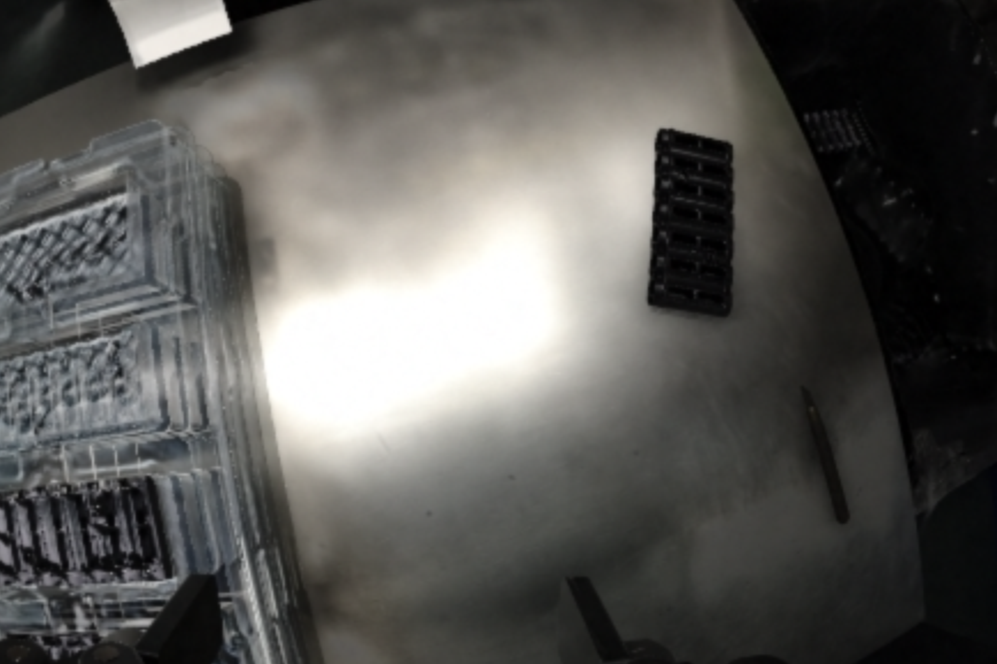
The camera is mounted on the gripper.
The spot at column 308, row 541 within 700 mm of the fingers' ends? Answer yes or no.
yes
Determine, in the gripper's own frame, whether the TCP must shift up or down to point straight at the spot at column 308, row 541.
down
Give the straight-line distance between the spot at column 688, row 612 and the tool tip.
360 mm
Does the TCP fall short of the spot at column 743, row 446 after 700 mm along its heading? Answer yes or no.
no
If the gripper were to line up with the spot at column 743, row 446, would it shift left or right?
right
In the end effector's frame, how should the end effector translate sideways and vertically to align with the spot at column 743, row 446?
right 257 mm; down 51 mm
